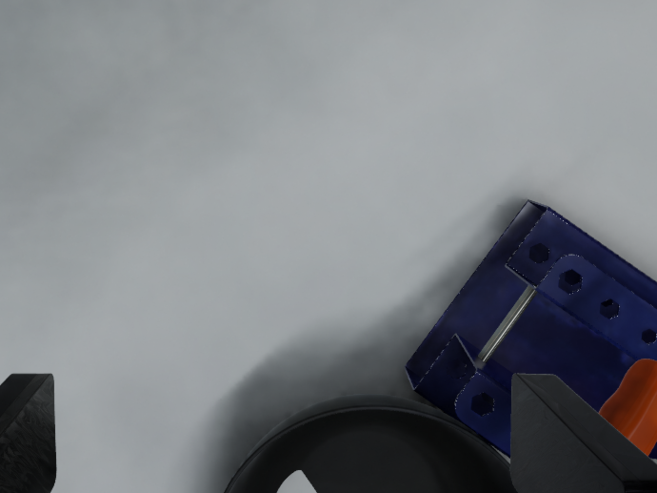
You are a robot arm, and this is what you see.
wrist cam up-down from the gripper axis to the orange handled wrench seen at x=630, y=415 (centimeters; positive means down) = 5
point x=483, y=441 height off gripper centerline, wrist view (centimeters; count down as positive) = 10
the orange handled wrench seen at x=630, y=415 sideways distance from gripper (centimeters; use signs: + is right) = 13
point x=483, y=441 side-to-side offset relative to the gripper (centimeters; count right as positive) = 10
point x=144, y=63 alignment move from the tool axis (centimeters; use signs: + is right and down) = [-7, -9]
camera-to-orange handled wrench seen at x=630, y=415 distance (centimeters) = 24
end effector to point x=483, y=441 axial (centimeters) = 17
